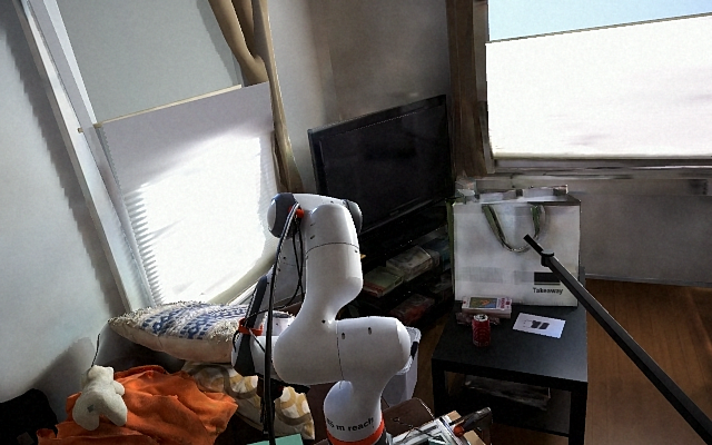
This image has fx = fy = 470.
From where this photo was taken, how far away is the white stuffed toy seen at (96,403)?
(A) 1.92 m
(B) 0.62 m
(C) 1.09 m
C
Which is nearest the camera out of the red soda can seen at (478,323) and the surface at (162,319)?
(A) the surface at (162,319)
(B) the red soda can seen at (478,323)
A
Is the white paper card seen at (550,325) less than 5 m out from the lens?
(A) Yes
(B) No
A
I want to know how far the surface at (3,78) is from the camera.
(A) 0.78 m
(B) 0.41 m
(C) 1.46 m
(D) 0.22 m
C
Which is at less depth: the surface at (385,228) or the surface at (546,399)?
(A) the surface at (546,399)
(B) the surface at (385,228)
A
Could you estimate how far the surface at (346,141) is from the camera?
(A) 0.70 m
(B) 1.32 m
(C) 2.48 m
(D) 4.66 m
C
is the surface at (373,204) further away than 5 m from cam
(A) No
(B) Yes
A
